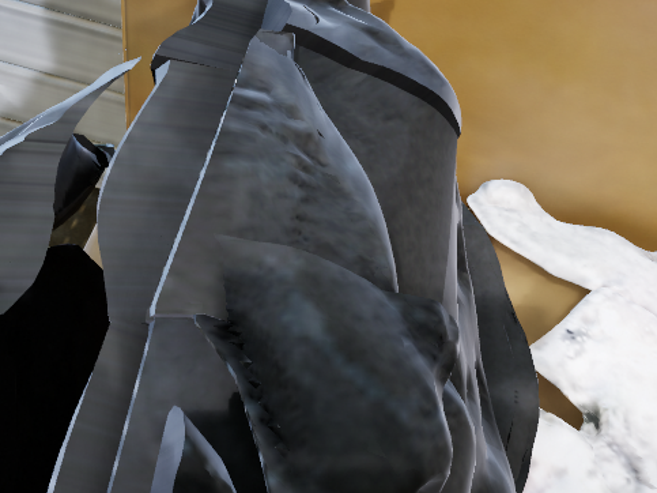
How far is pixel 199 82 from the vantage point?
0.840 ft

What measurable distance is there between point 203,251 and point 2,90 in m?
0.634

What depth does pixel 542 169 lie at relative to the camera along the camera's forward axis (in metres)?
0.461

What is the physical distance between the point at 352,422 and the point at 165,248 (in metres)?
0.114

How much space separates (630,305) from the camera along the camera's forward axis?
1.377 ft

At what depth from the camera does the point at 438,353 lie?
0.510 feet

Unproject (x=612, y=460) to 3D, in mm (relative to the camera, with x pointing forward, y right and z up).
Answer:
(355, 138, -104)

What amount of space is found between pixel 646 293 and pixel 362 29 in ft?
0.878

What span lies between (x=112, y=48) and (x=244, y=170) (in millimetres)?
519

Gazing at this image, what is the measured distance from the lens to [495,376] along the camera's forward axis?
311 mm

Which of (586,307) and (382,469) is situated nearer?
(382,469)

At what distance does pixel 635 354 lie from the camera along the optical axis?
398 mm

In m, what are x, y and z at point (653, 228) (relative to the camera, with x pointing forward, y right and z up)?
(0.491, 0.218, 0.012)

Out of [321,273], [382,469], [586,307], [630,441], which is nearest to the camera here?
[382,469]

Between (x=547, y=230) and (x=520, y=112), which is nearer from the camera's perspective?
(x=520, y=112)

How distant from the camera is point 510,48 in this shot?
39.1cm

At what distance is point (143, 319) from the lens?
0.693ft
